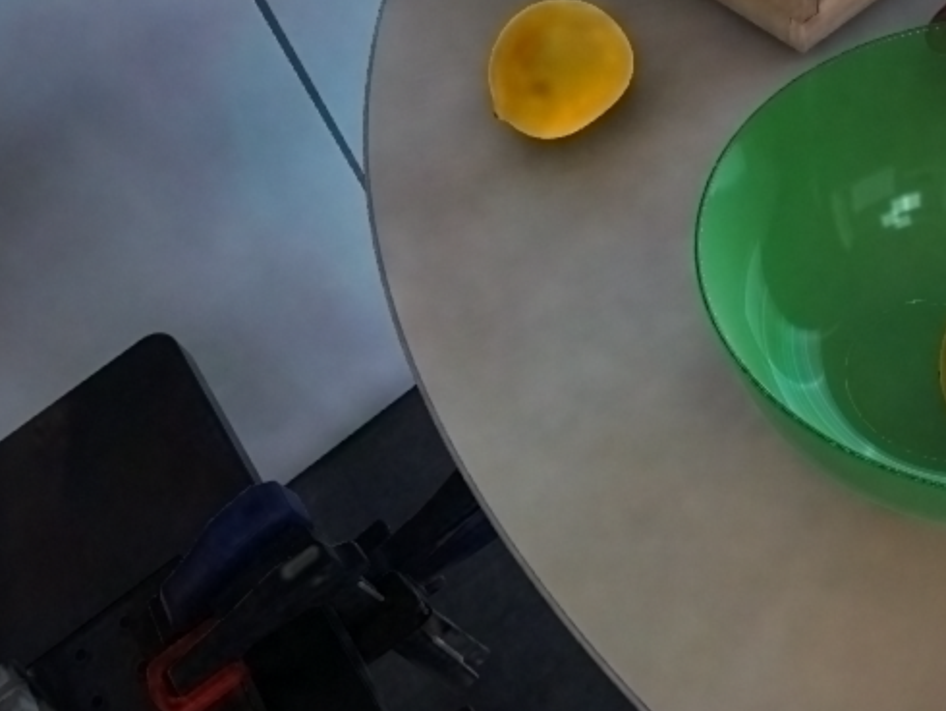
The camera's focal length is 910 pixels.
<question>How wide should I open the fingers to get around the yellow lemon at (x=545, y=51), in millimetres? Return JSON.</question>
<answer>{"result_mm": 59}</answer>
